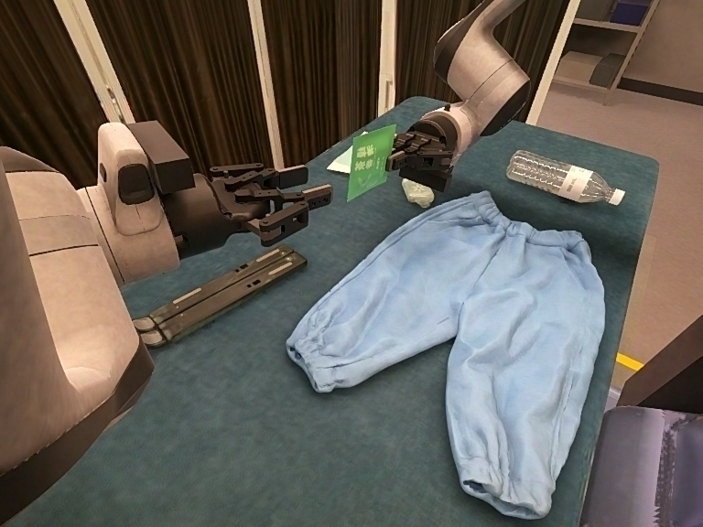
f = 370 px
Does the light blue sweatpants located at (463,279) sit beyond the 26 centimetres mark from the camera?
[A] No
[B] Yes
B
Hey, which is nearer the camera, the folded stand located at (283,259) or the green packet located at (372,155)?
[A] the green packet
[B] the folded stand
A
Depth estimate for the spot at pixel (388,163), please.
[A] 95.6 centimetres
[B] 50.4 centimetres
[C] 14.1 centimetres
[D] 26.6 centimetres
B
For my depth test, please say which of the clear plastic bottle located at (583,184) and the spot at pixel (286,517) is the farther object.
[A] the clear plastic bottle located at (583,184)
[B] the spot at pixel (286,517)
A
